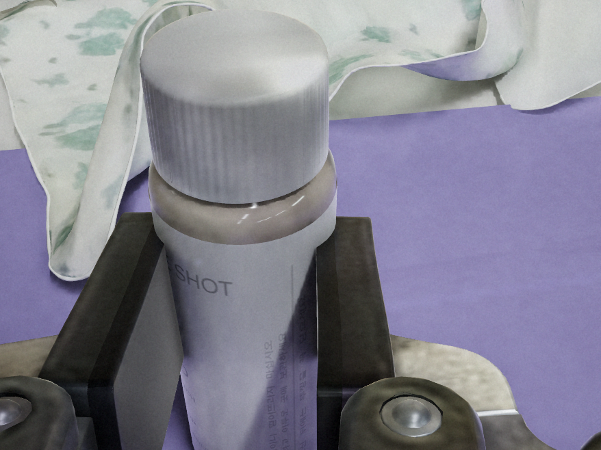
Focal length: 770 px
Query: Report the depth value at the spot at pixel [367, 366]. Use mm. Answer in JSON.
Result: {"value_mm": 75}
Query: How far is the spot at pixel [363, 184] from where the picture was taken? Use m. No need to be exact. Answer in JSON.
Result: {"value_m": 0.19}
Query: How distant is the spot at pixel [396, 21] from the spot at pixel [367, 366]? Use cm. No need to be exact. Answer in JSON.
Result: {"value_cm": 19}
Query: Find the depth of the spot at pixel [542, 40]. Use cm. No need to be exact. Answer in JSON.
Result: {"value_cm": 22}
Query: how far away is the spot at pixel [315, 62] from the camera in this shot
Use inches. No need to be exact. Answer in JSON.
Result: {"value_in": 3}
